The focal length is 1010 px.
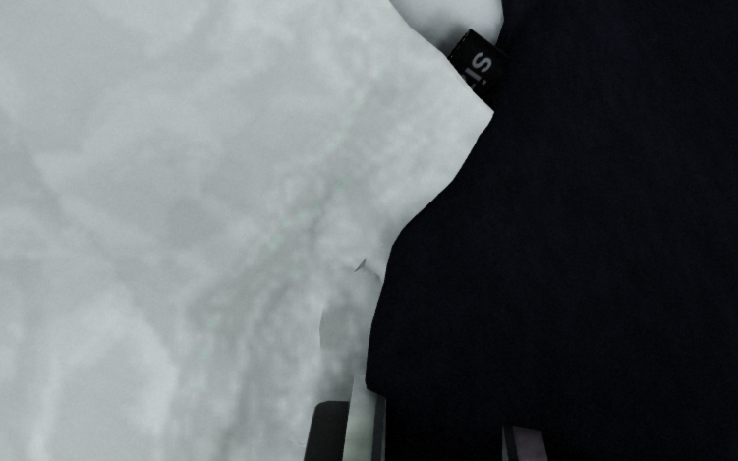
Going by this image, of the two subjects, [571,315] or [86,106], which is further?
[86,106]

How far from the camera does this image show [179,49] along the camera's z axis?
7.49 inches

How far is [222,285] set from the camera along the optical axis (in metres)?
0.21

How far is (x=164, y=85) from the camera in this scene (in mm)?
193

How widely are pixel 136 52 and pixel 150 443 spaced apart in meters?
0.08

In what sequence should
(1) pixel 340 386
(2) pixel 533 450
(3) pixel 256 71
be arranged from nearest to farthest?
1. (2) pixel 533 450
2. (3) pixel 256 71
3. (1) pixel 340 386

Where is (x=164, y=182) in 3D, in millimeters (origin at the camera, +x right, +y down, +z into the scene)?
(-40, -9, 200)

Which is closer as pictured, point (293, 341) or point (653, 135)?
point (653, 135)

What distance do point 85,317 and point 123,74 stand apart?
2.10 inches

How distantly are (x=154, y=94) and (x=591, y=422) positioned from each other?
101mm

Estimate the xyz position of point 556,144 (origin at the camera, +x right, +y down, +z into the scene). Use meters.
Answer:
(0.034, -0.016, 0.185)

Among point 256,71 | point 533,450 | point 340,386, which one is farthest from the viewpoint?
point 340,386

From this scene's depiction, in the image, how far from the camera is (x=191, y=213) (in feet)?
0.67

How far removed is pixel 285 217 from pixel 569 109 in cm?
5.9

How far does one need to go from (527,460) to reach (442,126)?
6.5 centimetres

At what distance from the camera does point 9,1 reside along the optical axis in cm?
19.3

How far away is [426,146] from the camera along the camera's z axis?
0.635ft

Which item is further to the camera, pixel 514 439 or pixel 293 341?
pixel 293 341

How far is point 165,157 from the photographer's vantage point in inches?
7.81

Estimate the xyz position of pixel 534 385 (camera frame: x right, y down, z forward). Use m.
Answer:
(0.029, 0.027, 0.175)

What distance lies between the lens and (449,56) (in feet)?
0.65

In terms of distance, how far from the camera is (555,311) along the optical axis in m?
0.18

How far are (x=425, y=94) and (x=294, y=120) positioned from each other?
0.03 m
